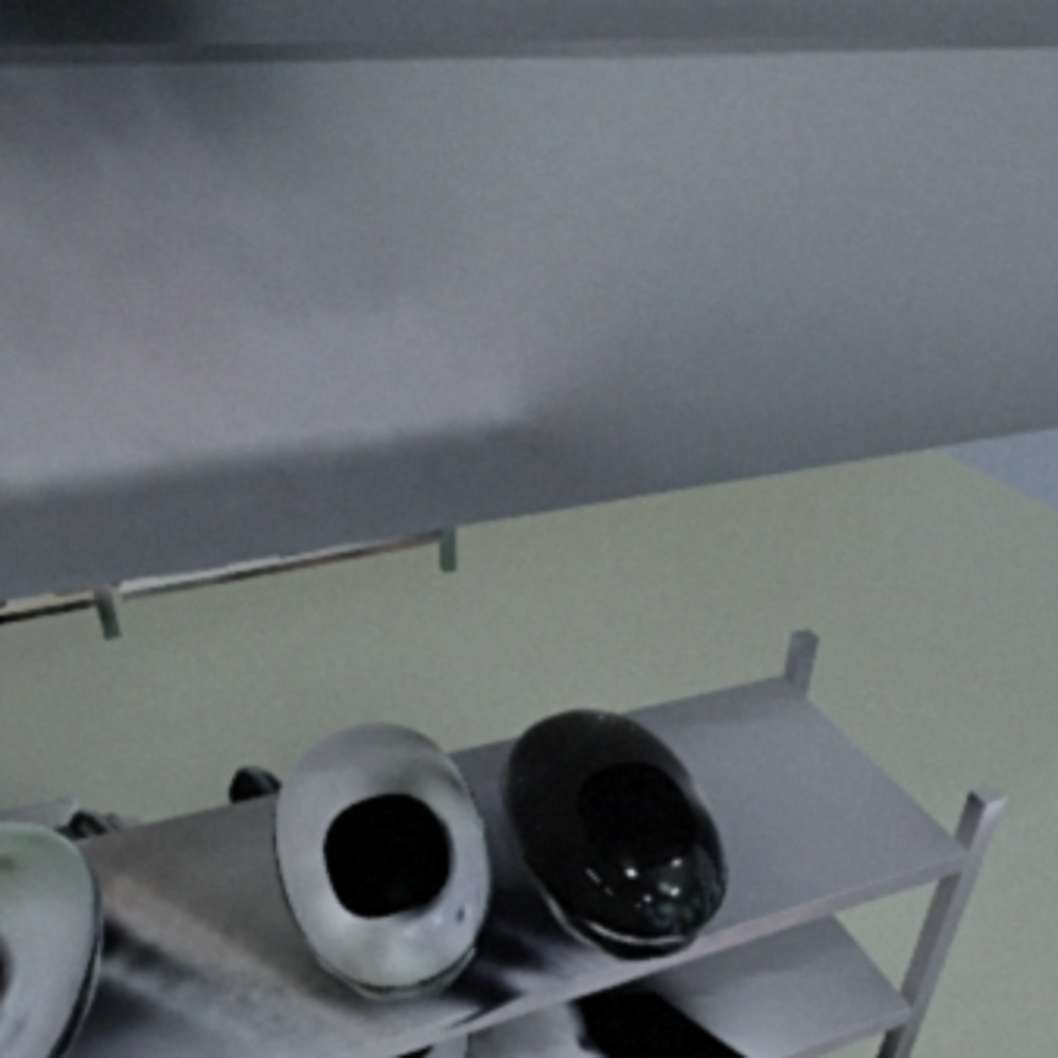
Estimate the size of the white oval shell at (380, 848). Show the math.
Actual size ≈ 43.7 cm
Endpoints: (350, 725), (418, 997)
Apparent size = √((418 − 350)² + (997 − 725)²) = 280 px
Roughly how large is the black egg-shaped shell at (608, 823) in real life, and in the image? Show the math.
Actual size ≈ 42.7 cm
Endpoints: (555, 716), (674, 954)
Apparent size = √((674 − 555)² + (954 − 716)²) = 266 px
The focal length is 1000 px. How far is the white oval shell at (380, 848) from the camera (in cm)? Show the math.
Depth = focal length × actual size ÷ apparent size = 1000 × 43.7 ÷ 280 = 156.1 cm
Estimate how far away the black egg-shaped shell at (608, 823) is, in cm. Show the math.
Depth = focal length × actual size ÷ apparent size = 1000 × 42.7 ÷ 266 = 160.5 cm
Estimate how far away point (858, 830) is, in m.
1.784
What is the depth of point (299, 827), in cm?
149.3
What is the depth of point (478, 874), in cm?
147.7
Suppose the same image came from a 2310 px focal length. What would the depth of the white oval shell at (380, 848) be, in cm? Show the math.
Depth = focal length × actual size ÷ apparent size = 2310 × 43.7 ÷ 280 = 360.5 cm
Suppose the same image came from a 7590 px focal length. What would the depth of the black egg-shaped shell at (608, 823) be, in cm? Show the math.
Depth = focal length × actual size ÷ apparent size = 7590 × 42.7 ÷ 266 = 1218.4 cm
